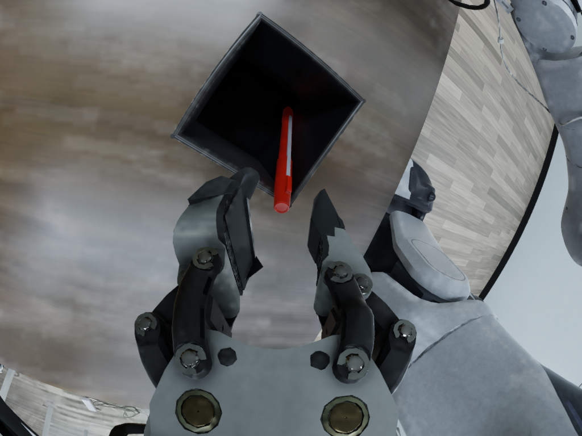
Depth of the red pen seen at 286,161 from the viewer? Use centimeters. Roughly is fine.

17 cm.

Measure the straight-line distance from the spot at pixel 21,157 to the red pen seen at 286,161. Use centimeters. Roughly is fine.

31 cm.

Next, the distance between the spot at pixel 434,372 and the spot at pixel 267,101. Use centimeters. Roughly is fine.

37 cm.

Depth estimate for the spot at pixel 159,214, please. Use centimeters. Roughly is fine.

25 cm.

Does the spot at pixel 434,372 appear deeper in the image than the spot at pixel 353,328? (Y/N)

Y.

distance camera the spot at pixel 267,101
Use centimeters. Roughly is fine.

24 cm.

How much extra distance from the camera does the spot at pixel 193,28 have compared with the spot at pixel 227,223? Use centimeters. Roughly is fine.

9 cm.

